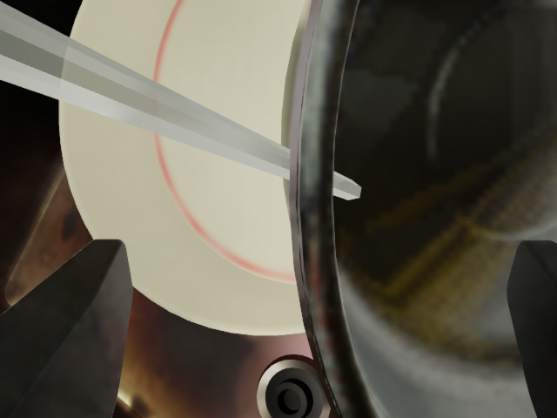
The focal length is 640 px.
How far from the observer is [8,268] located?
0.385 m

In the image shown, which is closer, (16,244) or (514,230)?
(514,230)

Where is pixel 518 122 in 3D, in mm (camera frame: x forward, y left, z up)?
(212, -80, 29)

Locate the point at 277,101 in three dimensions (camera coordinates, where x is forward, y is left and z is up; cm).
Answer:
(26.3, 0.1, 4.4)

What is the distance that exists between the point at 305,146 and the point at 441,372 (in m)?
0.139

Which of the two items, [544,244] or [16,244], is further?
[16,244]

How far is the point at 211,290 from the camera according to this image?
0.904 feet

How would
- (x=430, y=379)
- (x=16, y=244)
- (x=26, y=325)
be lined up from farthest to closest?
(x=16, y=244) → (x=430, y=379) → (x=26, y=325)

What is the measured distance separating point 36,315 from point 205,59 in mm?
222

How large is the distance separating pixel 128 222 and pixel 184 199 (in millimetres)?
35

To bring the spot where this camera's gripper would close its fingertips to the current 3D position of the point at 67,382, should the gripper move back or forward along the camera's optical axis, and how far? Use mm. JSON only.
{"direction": "back", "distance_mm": 23}

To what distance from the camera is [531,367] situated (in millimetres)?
83

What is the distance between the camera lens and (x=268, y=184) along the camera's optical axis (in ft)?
0.864

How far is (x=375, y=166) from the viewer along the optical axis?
0.196 meters

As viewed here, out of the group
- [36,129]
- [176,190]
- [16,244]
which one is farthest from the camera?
[16,244]

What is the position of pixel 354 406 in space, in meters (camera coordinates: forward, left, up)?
(0.122, -0.015, -0.038)

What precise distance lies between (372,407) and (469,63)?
12.0cm

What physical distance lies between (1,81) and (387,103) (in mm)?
215

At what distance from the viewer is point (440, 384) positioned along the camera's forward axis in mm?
213

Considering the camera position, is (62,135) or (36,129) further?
(36,129)

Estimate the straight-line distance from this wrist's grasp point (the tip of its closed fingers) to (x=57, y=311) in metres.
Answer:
0.037

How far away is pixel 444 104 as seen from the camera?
0.655 ft

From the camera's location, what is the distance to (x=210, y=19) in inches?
10.89

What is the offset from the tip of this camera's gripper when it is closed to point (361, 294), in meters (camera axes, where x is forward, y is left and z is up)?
(0.112, -0.021, -0.019)

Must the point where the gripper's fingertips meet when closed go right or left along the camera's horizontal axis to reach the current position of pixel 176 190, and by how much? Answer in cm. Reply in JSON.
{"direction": "left", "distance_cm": 5.0}

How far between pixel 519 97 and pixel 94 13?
7.65 inches

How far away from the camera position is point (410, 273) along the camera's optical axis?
21.0 cm
